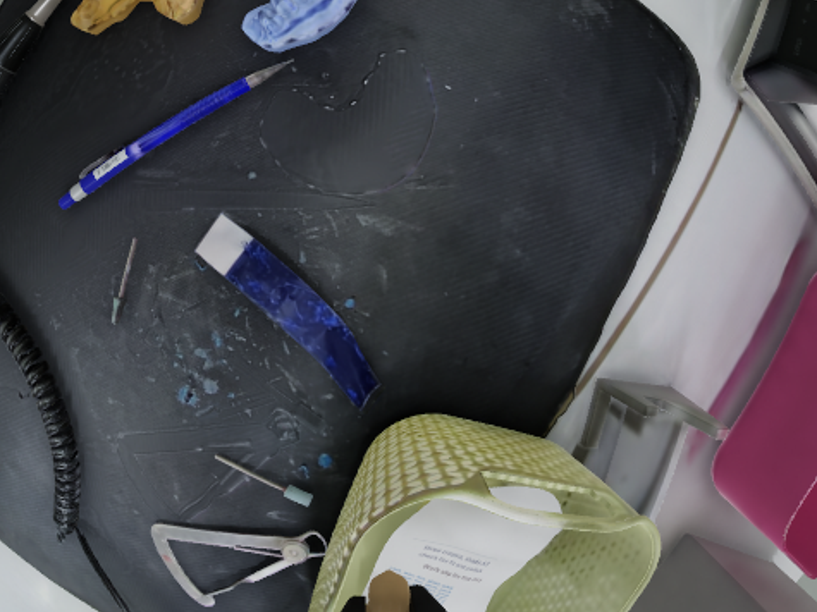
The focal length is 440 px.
**up or down, gripper frame, gripper line to the blue mechanical pencil located at x=147, y=140, how far**
Up: 131 millimetres.

**Along the approach direction, how far is the blue articulating paper strip located at x=234, y=257 past the fingertips?**
108 millimetres.

**The blue articulating paper strip located at x=234, y=257 — how much sideways and how much up or down to line up?**
Left: 61 millimetres, then up: 77 millimetres.

